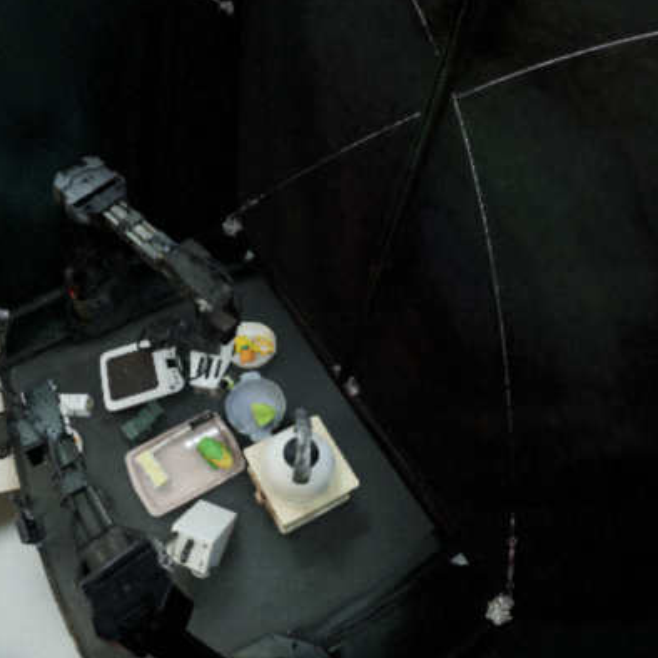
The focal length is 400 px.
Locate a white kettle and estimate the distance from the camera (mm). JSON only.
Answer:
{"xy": [286, 485], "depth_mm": 569}

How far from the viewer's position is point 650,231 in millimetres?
247

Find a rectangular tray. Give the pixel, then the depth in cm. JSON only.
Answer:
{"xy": [179, 455], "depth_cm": 72.2}

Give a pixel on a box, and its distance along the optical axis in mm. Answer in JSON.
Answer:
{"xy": [281, 511], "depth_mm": 588}

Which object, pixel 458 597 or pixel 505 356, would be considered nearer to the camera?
pixel 505 356

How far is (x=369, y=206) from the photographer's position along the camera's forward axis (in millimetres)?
577

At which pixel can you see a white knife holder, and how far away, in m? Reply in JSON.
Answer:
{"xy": [216, 530], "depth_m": 0.559}

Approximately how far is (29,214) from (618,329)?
3.694ft

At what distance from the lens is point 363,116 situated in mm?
507

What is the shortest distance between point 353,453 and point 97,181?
700mm

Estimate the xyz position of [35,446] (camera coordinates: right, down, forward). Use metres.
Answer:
(-0.350, 0.130, 0.365)

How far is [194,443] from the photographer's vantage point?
742 mm

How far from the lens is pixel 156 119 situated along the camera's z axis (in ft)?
2.49

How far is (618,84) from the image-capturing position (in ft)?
0.71

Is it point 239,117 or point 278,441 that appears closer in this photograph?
point 278,441

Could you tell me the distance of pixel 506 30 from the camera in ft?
0.91

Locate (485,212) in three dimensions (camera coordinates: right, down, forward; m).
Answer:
(0.170, -0.131, 0.402)

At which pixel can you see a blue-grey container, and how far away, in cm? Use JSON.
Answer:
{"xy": [237, 404], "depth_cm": 80.0}

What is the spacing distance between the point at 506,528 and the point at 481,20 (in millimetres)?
693

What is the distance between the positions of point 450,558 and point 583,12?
2.763 ft

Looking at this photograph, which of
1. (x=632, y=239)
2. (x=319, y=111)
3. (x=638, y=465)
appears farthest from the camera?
(x=319, y=111)

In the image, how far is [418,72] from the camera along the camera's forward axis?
1.292 feet
